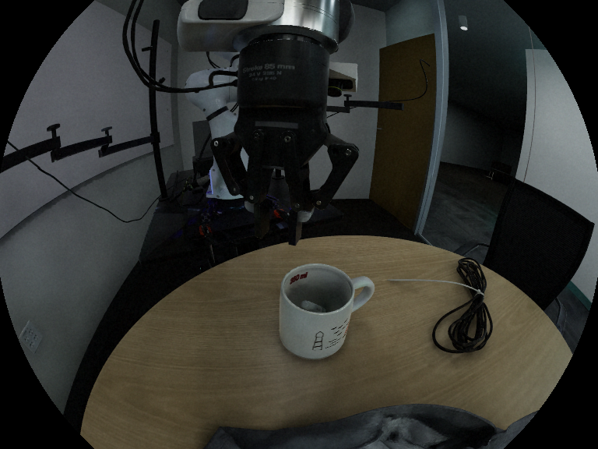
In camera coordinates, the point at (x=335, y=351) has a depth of 252 mm.
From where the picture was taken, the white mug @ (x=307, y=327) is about 212 mm away.
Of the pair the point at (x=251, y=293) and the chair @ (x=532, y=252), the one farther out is the chair @ (x=532, y=252).
